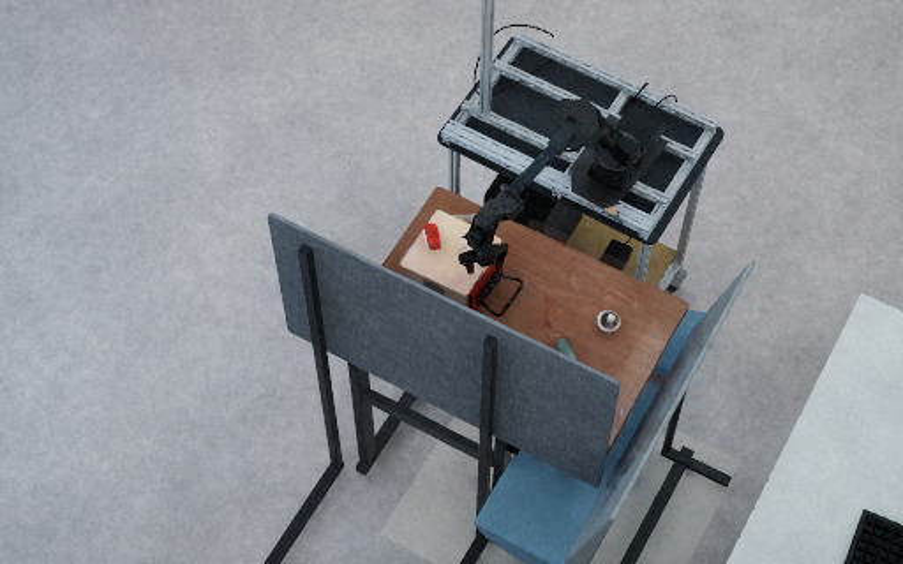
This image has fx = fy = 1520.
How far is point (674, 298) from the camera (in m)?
3.157
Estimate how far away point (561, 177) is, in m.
3.290
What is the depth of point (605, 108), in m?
3.432
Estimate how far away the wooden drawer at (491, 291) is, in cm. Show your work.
True span ≈ 8.9 cm
Edge pixels: (476, 281), (511, 304)
Span in the image = √((511 - 476)² + (304 - 281)²) = 42 px
Distance from the camera = focal length × true span / span in the image = 1520 × 8.9 / 42 = 322.1 cm
